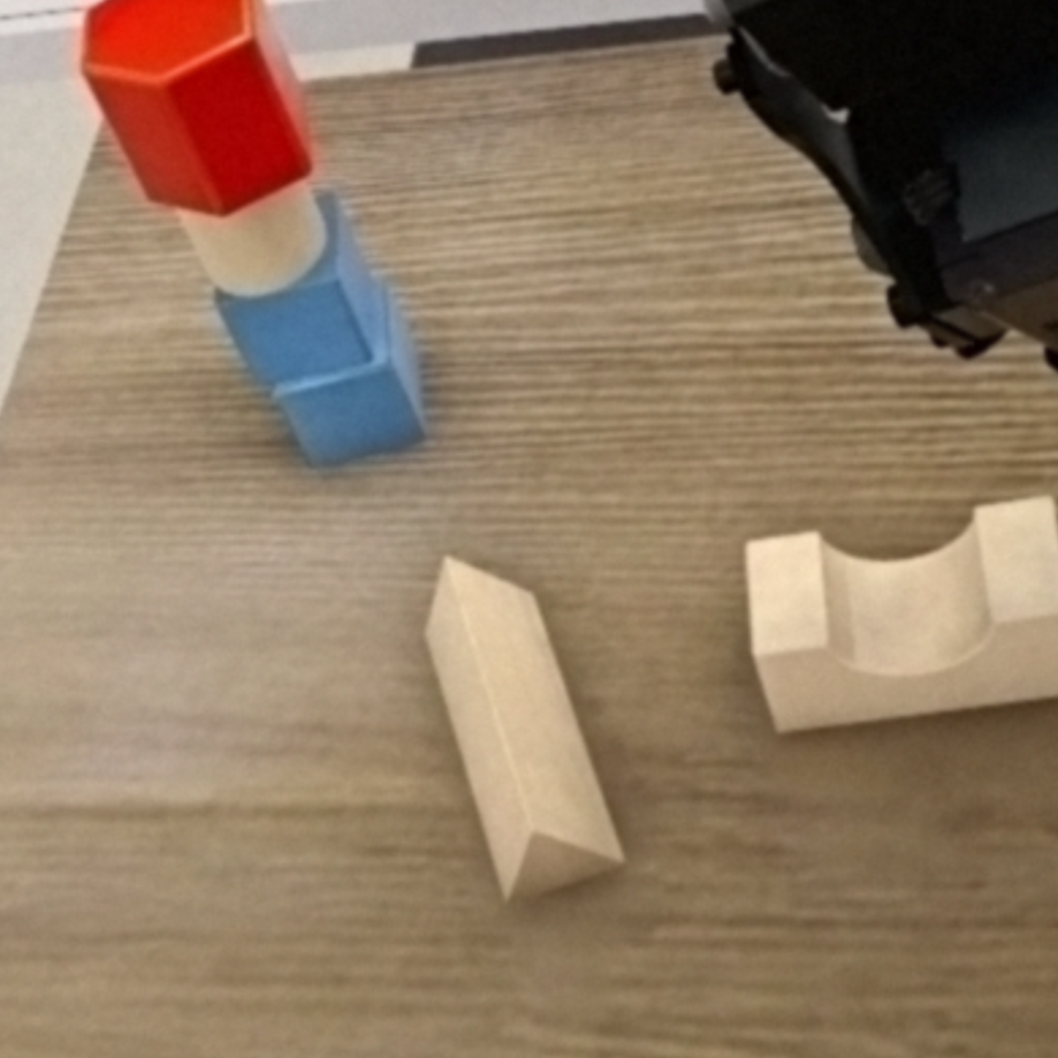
the wooden triangular prism at (543, 779) aperture needed	26 mm.
depth of the blue cube at (324, 305)	555 mm.
estimated 3D distance, the wooden triangular prism at (543, 779) to the blue cube at (324, 305)	123 mm.
